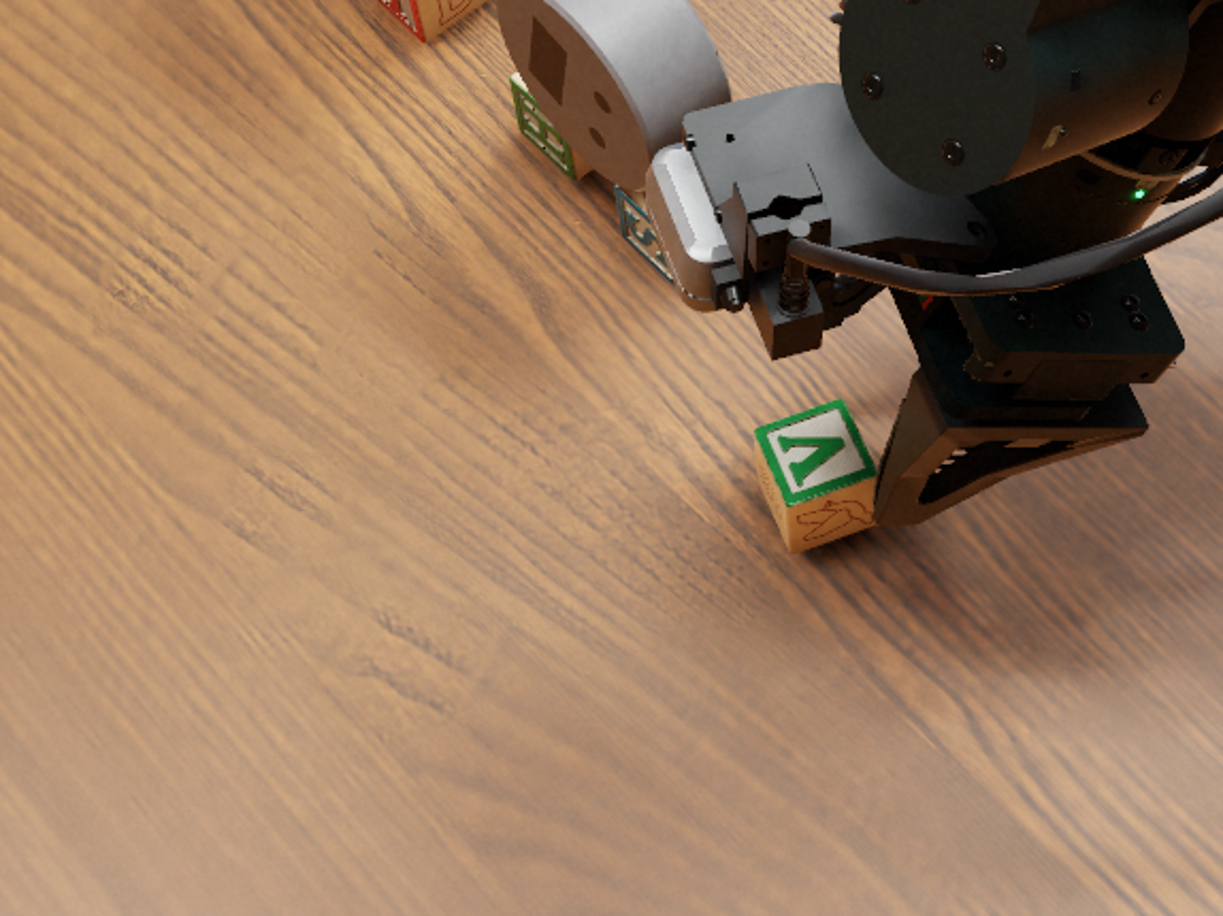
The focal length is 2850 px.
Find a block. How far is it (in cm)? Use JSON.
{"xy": [825, 478], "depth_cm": 83.7}
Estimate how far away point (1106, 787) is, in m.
0.81
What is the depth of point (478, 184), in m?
0.94
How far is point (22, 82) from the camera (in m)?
0.97
